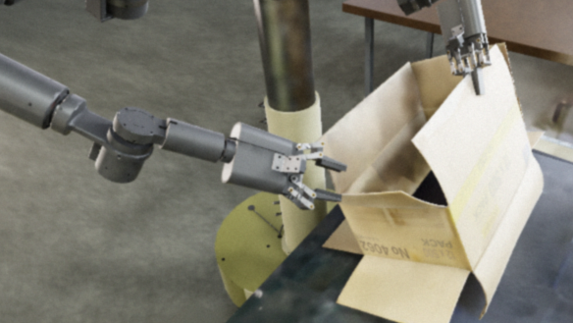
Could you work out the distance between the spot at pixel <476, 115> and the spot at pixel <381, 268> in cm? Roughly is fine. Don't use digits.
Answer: Thirty-nine centimetres
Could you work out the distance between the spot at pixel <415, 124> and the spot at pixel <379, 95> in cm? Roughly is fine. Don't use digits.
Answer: Nineteen centimetres
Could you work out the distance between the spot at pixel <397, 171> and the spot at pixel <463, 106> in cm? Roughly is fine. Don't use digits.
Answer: Thirty-three centimetres
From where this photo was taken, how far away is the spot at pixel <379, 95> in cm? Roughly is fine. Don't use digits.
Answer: One hundred sixteen centimetres
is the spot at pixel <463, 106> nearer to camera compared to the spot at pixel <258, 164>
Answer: No
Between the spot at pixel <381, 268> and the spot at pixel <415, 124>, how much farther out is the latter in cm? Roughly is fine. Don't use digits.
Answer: Twenty-six centimetres
